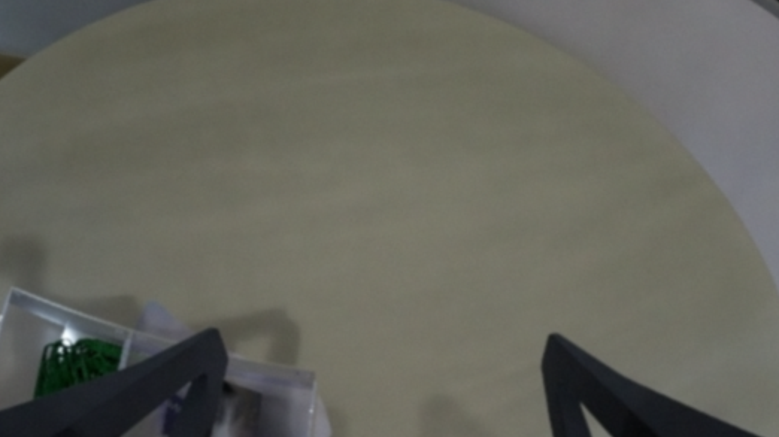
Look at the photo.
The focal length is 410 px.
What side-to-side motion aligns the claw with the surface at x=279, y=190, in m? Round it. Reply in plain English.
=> I need to move sideways to line up with the surface at x=279, y=190, and the move is 0.07 m left.
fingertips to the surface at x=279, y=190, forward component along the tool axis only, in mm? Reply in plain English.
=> Along the gripper's pointing direction, the surface at x=279, y=190 lies ahead of the fingertips by 140 mm.
